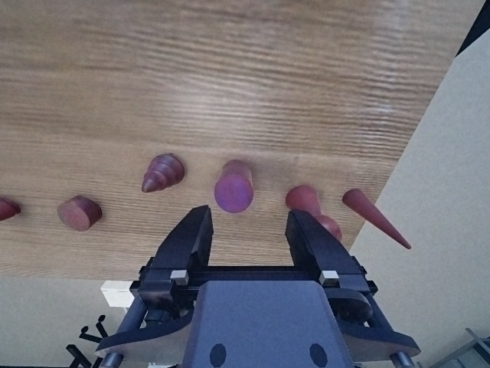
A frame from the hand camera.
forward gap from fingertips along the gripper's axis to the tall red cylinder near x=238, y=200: 38 millimetres.
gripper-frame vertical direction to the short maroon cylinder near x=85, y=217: Down.
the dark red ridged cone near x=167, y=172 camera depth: 149 millimetres.
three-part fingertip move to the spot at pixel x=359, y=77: 97 millimetres to the right; 87 millimetres up; 83 millimetres forward.
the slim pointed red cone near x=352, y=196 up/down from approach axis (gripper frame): 27 millimetres down.
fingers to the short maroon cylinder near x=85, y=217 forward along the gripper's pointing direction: 56 millimetres.
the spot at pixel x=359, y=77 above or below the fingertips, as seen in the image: Above.
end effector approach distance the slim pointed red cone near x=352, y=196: 68 millimetres.
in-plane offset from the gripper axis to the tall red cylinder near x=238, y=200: 9 millimetres to the left; 11 millimetres down.
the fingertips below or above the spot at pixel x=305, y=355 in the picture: Above.
